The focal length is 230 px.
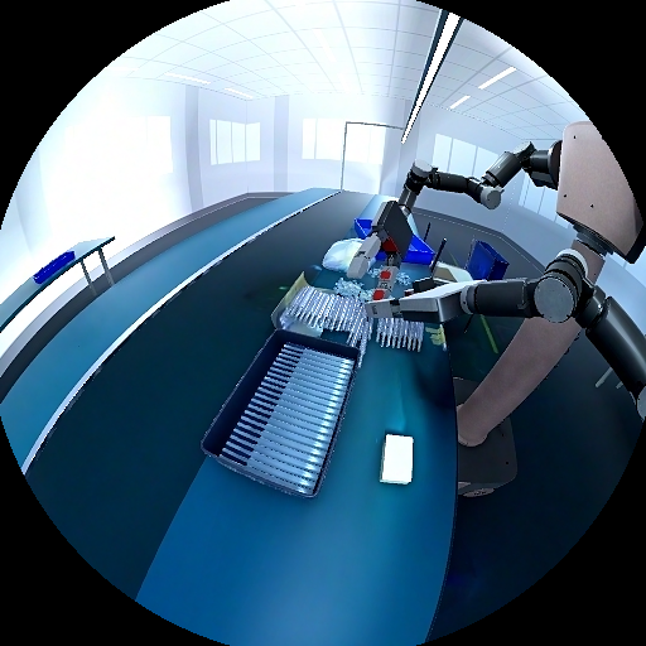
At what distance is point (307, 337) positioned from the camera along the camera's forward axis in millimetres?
430

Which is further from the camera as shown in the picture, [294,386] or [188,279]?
[188,279]

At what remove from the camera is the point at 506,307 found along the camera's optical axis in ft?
0.752

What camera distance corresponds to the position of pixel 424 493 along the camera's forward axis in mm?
259

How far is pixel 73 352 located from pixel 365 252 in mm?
885

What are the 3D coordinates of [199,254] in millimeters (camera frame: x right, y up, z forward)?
(-534, 298, 877)

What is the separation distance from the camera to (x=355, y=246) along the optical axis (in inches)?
28.60

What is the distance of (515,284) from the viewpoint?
0.215 m

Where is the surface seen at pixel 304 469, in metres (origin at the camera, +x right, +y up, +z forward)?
(-0.024, -0.194, 0.263)

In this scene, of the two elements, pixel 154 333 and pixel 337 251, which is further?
pixel 337 251

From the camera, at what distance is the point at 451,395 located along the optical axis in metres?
0.402

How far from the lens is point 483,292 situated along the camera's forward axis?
0.265 metres

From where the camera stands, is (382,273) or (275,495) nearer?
(275,495)

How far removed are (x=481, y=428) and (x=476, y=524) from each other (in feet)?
1.745

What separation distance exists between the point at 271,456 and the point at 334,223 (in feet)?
4.175

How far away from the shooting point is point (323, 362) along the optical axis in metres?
0.402

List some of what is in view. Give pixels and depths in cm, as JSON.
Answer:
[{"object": "small white box", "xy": [393, 456], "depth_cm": 29.8}, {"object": "blue bin", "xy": [485, 251], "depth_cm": 132.8}, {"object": "dark crate", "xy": [276, 451], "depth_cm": 27.5}]

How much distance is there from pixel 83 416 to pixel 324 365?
0.559 m
